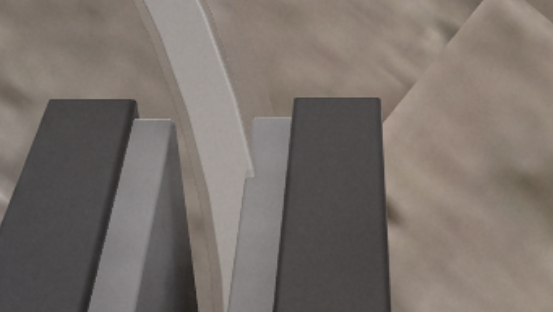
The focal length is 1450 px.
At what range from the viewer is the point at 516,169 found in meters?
0.187

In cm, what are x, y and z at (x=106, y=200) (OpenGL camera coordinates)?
(-1.2, -0.3, -10.1)

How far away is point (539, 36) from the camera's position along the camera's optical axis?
184mm

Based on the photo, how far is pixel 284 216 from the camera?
0.099 metres

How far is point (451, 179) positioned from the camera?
18.9 cm

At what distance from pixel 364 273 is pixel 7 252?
0.078ft

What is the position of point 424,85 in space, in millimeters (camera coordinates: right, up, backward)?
(19, 9, -189)

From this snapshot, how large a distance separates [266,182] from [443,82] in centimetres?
8.8

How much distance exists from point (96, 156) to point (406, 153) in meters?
0.090

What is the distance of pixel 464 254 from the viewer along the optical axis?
0.190 m

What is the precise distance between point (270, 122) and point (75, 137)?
0.014 metres

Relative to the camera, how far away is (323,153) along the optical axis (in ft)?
0.341

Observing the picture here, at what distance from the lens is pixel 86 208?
101 millimetres

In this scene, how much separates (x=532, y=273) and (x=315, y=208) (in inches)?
3.72

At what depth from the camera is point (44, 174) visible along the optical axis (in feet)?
0.341

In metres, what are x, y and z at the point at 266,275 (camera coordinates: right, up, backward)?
(-0.001, -0.008, -0.095)

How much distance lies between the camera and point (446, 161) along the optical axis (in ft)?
0.620
